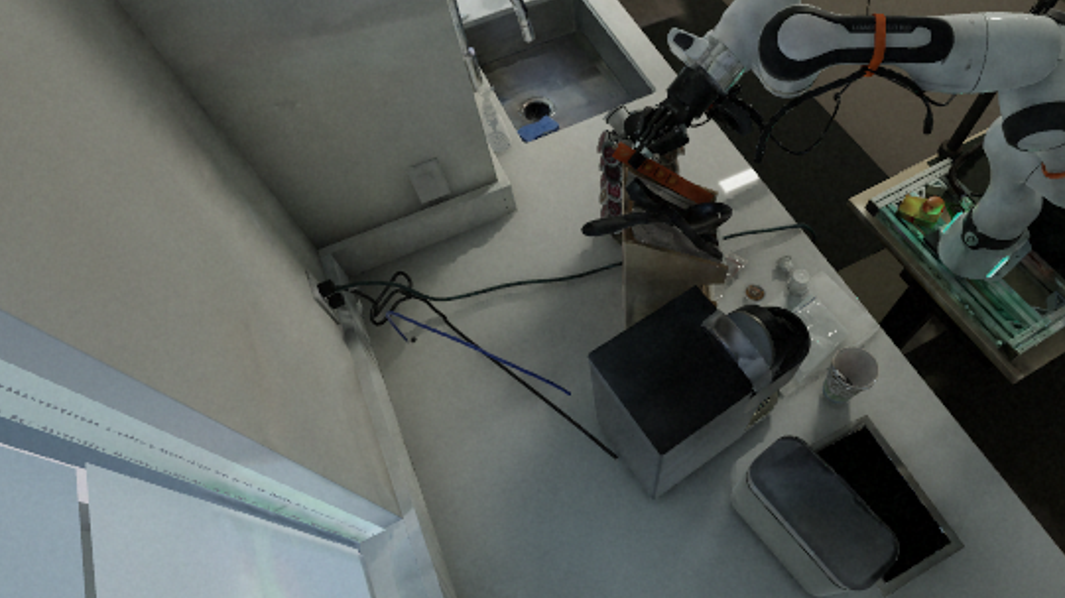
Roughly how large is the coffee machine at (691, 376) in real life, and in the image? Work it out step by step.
True size ≈ 40.3 cm
Endpoints: (608, 436), (786, 309)
Size in the image = √((786 - 608)² + (436 - 309)²) = 219 px
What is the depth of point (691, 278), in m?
1.075
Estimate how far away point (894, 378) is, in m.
1.284
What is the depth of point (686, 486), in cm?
118.7
